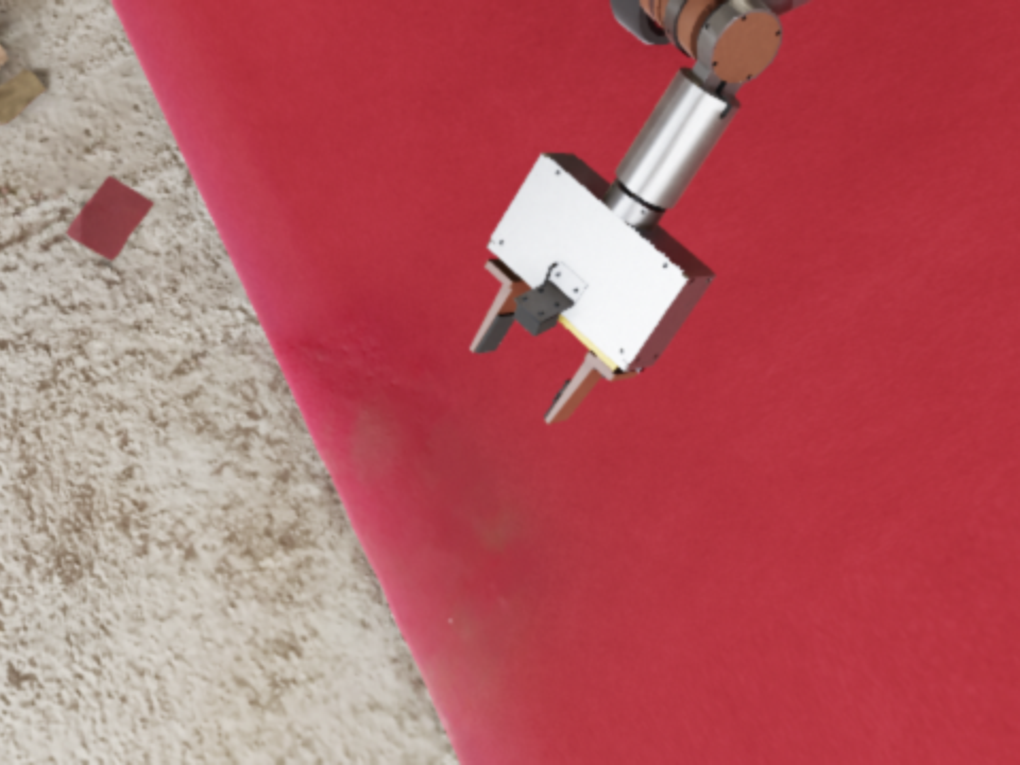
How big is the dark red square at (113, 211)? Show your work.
Physical size ≈ 8.5 cm
Edges: (88, 248), (131, 187)
Size in the image = √((131 − 88)² + (248 − 187)²) = 75 px
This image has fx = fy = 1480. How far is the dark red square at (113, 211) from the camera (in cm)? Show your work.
Depth = focal length × physical size ÷ size in the image = 1480 × 8.5 ÷ 75 = 167.7 cm
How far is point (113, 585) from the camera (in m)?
1.406
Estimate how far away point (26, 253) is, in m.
1.580
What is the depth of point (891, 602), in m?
1.344
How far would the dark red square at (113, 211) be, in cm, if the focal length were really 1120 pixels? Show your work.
Depth = focal length × physical size ÷ size in the image = 1120 × 8.5 ÷ 75 = 126.9 cm
